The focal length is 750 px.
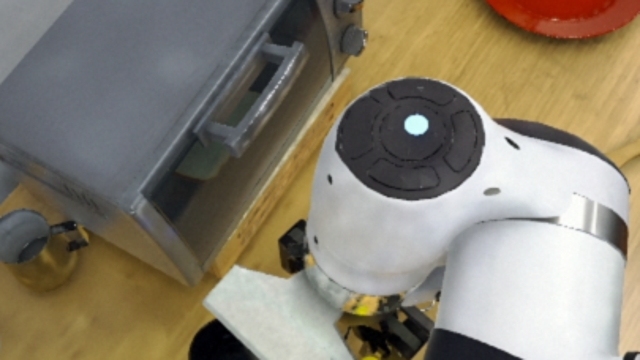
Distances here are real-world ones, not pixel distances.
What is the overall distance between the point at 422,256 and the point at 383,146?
0.075 metres

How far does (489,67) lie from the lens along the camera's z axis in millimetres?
1019

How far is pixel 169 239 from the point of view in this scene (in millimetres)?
720

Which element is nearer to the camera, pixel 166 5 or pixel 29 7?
pixel 166 5

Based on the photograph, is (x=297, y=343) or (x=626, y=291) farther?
(x=626, y=291)

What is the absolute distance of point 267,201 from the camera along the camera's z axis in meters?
0.900

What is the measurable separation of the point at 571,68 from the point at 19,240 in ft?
2.441

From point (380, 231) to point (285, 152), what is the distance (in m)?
0.522

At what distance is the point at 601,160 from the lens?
1.312 feet

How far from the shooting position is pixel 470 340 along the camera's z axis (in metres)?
0.360

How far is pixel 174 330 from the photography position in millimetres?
864

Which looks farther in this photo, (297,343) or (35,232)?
(35,232)

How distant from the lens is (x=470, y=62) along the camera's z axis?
1024 mm

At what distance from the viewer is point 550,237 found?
37.2 centimetres

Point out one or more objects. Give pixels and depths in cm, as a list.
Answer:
- gray toaster oven (133, 86): 72.3 cm
- wooden spatula (639, 149): 94.4 cm
- metal container (41, 266): 83.8 cm

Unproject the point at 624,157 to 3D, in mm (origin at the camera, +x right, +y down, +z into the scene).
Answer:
(383, -28, 939)

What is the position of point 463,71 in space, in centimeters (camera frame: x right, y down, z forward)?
(19.4, -14.6, 101.7)

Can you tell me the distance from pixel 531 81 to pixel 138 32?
530mm
